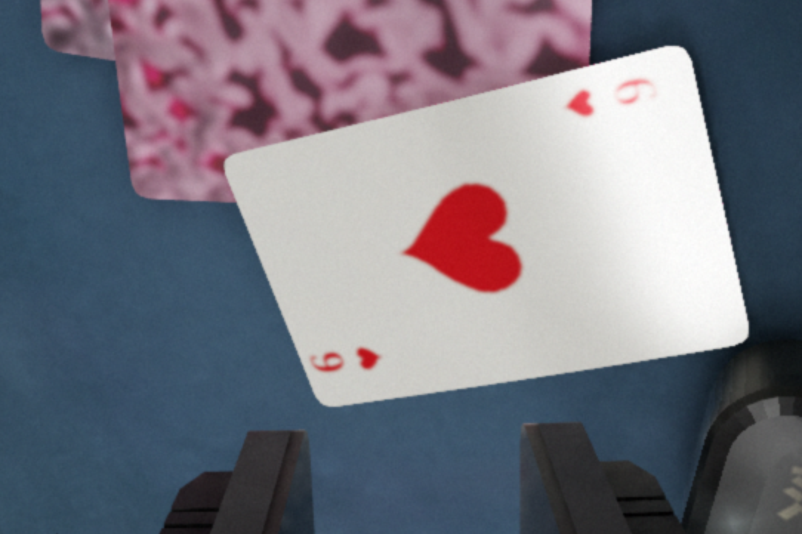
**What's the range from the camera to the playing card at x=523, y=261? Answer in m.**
0.242 m.

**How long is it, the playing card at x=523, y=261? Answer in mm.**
86 mm.

